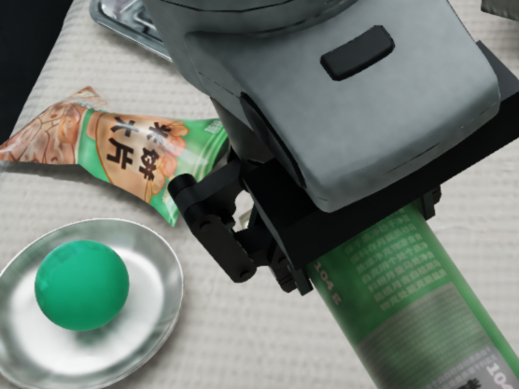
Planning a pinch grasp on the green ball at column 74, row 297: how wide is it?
2.4 inches
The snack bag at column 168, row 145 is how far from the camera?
26.4 inches
